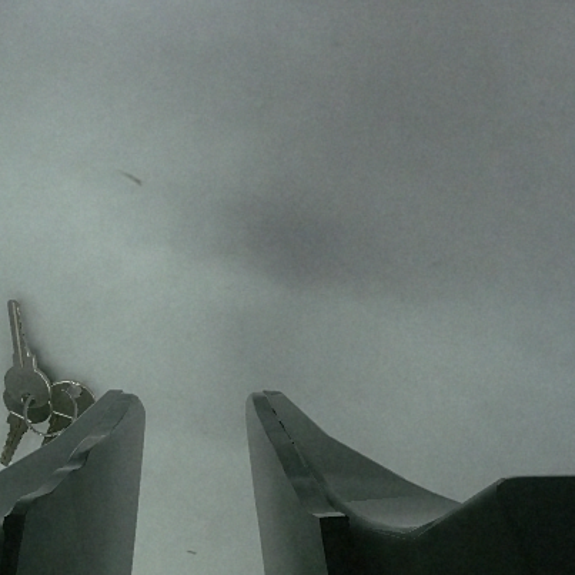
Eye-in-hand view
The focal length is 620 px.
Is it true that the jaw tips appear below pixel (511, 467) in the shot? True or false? False.
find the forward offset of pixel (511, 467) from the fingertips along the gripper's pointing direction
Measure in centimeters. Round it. For the fingertips to be even with pixel (511, 467), the arm must advance 4 centimeters.
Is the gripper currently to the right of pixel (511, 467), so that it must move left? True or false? False
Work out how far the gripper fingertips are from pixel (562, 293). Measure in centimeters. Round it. Measured at the fingertips, my distance to pixel (562, 293) is 15 centimeters.
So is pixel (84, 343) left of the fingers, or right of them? Relative to my fingers, pixel (84, 343) is on my left.
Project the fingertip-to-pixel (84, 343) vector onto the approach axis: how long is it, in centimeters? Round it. Measured along the approach axis, the fingertips are short of pixel (84, 343) by 6 centimeters.
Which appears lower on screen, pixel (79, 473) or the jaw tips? In the photo, pixel (79, 473) appears lower than the jaw tips.
